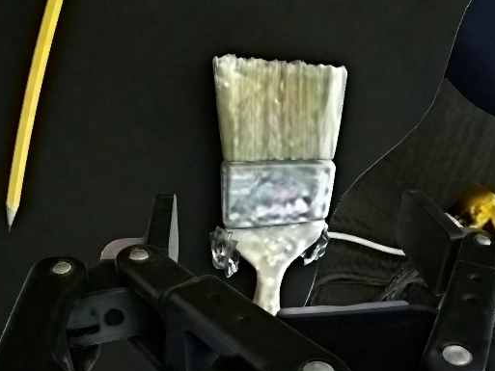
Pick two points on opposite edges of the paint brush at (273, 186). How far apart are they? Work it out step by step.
True size ≈ 5.4 cm
Endpoints: (220, 182), (331, 191)
Apparent size = √((331 - 220)² + (191 - 182)²) = 111 px
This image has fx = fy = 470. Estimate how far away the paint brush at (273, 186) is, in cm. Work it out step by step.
Distance from the camera = focal length × true size / apparent size = 470 × 5.4 / 111 = 22.9 cm
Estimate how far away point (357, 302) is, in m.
1.110
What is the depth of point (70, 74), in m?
0.209
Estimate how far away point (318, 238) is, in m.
0.237
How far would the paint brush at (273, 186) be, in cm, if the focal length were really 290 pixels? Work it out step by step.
Distance from the camera = focal length × true size / apparent size = 290 × 5.4 / 111 = 14.1 cm
